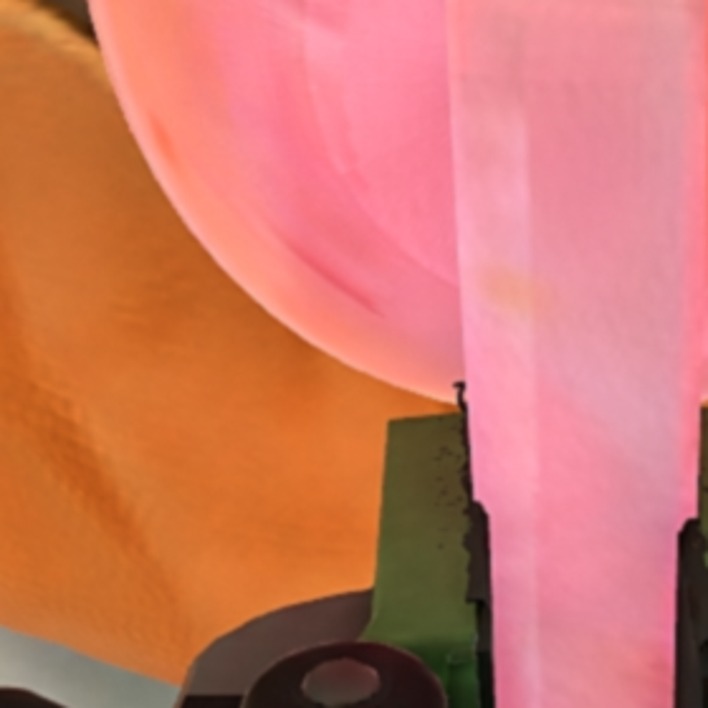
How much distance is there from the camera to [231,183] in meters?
0.133

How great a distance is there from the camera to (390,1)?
0.386ft

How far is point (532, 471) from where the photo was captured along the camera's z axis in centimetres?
11.0

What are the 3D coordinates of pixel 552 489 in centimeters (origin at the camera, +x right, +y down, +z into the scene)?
(1.4, 1.0, 11.0)

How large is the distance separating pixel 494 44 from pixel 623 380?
0.080ft

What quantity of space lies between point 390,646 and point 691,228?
32mm

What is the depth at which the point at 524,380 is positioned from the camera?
0.106 metres

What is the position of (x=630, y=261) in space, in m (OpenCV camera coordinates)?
(0.018, -0.006, 0.100)

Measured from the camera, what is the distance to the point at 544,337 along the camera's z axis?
104mm

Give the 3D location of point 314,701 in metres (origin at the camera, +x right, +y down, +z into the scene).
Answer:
(-0.002, 0.019, 0.087)

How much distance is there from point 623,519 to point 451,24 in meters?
0.037

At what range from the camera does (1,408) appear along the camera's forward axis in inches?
8.47

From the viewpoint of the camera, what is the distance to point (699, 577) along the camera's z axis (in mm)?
102

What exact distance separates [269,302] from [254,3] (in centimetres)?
3.5

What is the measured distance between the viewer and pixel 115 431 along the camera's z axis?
8.03 inches

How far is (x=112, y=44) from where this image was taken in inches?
5.83
